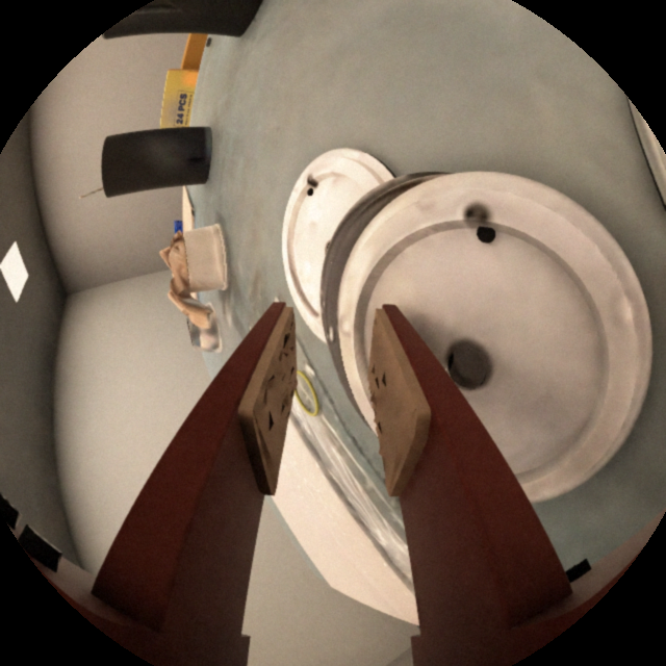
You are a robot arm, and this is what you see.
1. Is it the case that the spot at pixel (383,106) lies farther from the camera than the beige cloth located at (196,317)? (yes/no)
No.
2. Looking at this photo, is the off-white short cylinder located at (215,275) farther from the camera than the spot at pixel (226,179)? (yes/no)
Yes.
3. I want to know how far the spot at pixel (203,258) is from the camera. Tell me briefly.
Looks like 25.6 centimeters.
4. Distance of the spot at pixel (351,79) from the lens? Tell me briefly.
Roughly 7.4 centimeters from the viewpoint.
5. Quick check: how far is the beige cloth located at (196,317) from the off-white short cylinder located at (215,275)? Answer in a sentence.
I'd say 5.7 centimeters.
